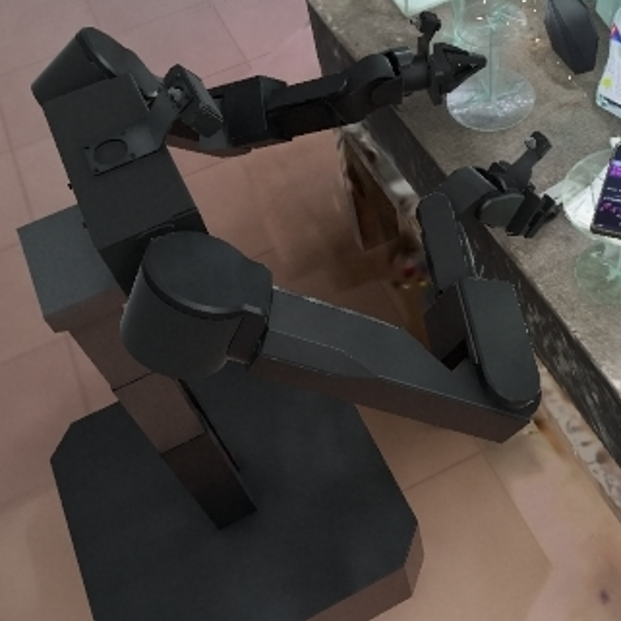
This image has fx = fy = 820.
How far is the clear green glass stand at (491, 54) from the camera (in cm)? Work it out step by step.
True size: about 20.5 cm
Opposite edges: (491, 0), (491, 131)
Size in the image = 131 - 0 = 131 px
Distance from the camera = focal length * true size / size in the image = 820 * 20.5 / 131 = 128.3 cm
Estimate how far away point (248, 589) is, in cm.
150.1
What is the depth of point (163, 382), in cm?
115.6
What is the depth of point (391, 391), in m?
0.90
